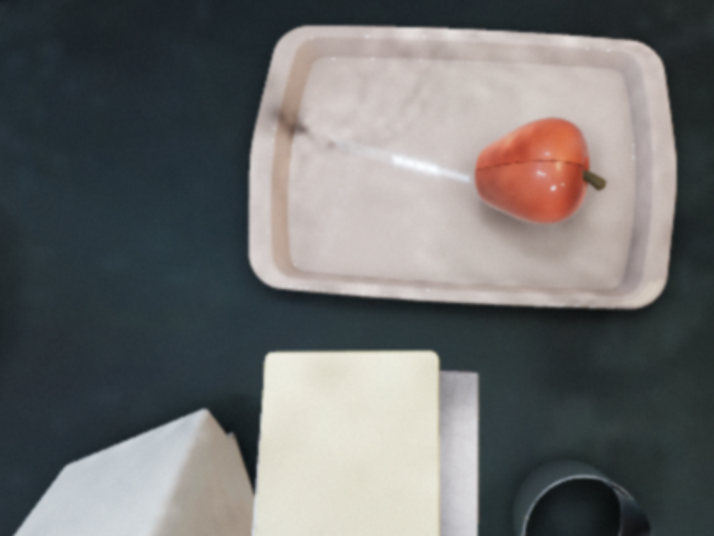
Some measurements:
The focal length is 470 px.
[INFO] the point at (9,128) depth: 32 centimeters
[INFO] the red toy fruit seen at (532,164) camera distance: 20 centimeters
[INFO] Euclidean distance the point at (640,351) to the red toy fruit seen at (532,164): 11 centimeters
[INFO] sensor-to-point at (504,58) distance: 26 centimeters
[INFO] spatial distance the point at (65,273) to the point at (463,305): 22 centimeters
